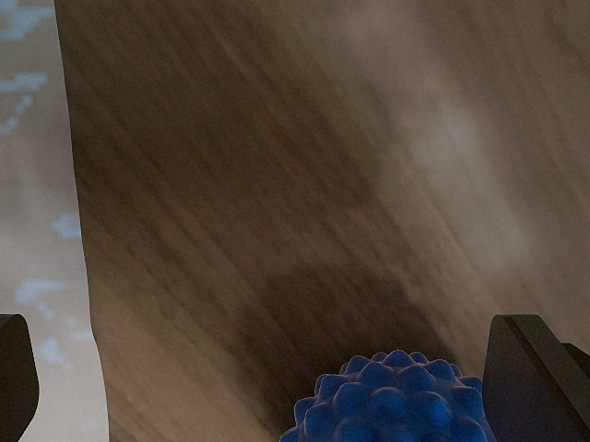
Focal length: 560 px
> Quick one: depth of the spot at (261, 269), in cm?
Approx. 15.9 centimetres
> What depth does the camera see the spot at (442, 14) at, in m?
Approx. 0.137 metres
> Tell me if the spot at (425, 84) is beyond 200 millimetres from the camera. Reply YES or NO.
NO
